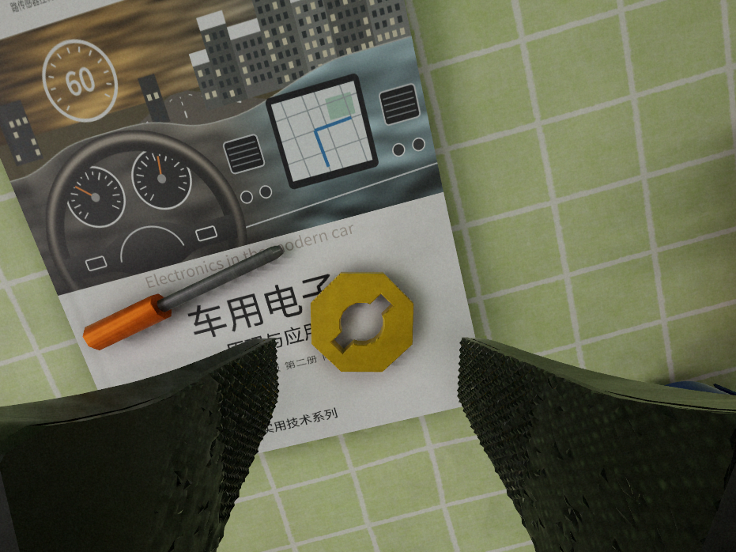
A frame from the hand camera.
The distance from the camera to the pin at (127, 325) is 12.9 centimeters.
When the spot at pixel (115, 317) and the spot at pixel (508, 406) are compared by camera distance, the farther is the spot at pixel (115, 317).
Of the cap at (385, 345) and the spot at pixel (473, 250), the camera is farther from the spot at pixel (473, 250).
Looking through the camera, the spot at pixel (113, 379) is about 14.6 centimeters away.
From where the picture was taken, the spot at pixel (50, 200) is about 13.3 centimeters away.
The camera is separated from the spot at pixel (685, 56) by 15.8 centimeters.
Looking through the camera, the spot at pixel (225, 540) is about 18.1 centimeters away.
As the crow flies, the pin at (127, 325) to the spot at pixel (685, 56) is 28.8 centimeters.
